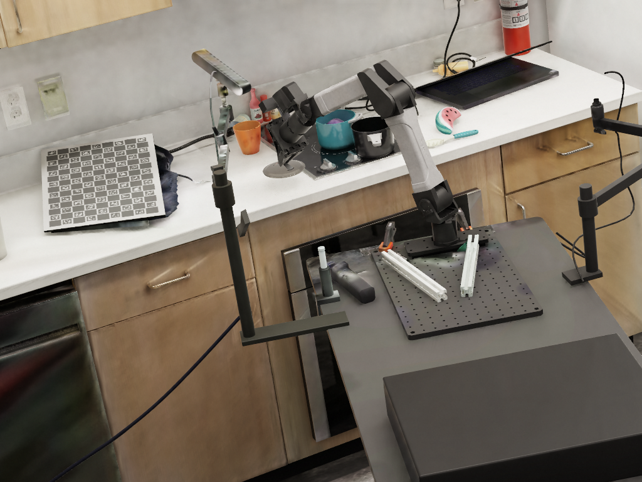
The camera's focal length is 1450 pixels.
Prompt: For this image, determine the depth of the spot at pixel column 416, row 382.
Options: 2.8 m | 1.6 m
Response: 2.8 m

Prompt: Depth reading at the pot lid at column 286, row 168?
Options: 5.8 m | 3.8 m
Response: 3.8 m

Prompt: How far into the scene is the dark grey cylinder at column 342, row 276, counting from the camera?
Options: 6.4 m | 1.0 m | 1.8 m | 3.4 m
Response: 3.4 m

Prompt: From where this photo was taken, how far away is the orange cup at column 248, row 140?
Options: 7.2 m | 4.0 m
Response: 4.0 m

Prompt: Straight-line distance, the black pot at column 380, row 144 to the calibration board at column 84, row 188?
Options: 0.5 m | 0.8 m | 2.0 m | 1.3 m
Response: 0.8 m

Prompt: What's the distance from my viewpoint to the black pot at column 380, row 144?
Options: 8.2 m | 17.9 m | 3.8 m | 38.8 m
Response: 3.8 m

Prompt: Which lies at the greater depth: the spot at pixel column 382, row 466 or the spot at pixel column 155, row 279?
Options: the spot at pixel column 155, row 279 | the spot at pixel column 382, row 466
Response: the spot at pixel column 155, row 279

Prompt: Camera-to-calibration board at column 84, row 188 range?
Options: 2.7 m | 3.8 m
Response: 3.8 m

